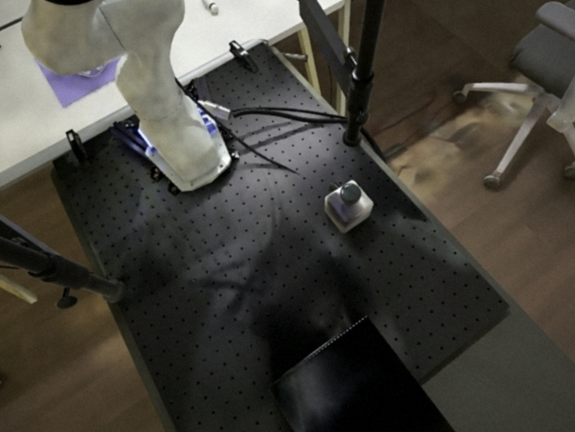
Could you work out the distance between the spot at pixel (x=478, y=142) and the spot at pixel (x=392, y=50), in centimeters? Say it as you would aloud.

Seventy centimetres.

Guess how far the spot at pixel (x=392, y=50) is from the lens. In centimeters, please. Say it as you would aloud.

One hundred ninety-eight centimetres.

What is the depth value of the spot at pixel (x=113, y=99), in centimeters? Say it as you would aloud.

One hundred five centimetres.

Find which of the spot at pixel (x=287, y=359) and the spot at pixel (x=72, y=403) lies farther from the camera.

The spot at pixel (x=72, y=403).

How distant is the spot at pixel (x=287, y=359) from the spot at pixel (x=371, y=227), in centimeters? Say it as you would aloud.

Thirty-two centimetres.

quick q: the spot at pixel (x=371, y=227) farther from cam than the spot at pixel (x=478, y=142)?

No.

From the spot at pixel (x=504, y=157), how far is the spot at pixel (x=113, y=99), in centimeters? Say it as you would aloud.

One hundred fifty-three centimetres.

